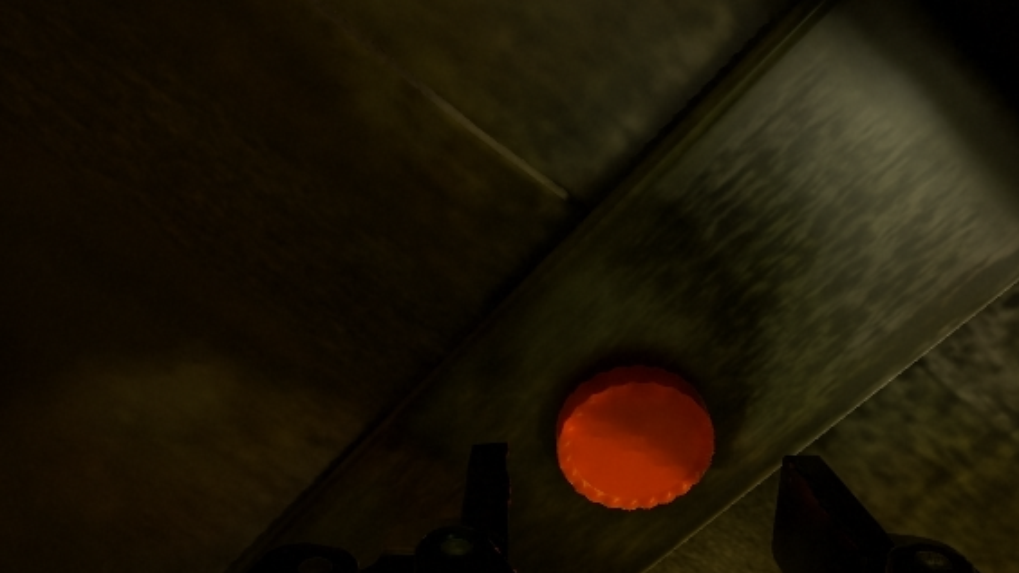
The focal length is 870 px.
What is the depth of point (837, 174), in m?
0.157
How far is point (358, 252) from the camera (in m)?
0.169
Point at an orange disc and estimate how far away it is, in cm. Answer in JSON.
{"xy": [649, 413], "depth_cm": 17.2}
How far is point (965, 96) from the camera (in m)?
0.151
